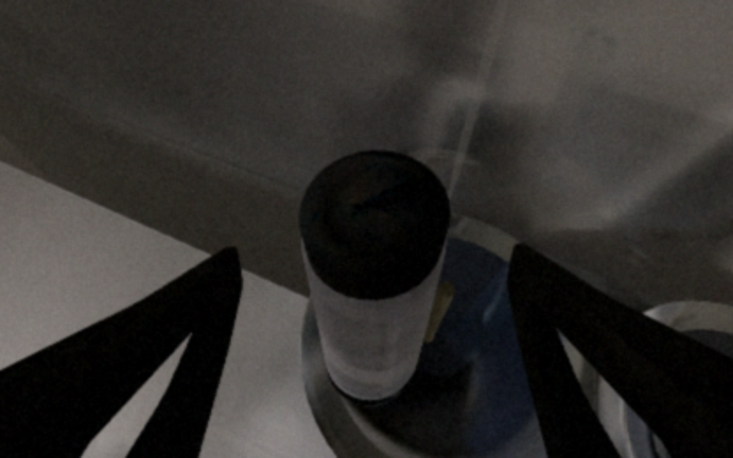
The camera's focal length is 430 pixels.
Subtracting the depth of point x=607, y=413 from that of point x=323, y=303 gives -8.7 centimetres.
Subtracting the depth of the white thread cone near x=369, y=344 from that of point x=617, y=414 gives 7.7 centimetres.
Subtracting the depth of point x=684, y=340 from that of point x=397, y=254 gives 2.5 centimetres.
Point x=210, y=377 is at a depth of 10.7 centimetres.
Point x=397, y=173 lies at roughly 10.6 centimetres from the camera.
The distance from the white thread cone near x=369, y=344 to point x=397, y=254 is 4.5 centimetres.
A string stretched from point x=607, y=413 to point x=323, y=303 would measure 15.9 centimetres.
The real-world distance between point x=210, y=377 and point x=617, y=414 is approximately 18.5 centimetres.
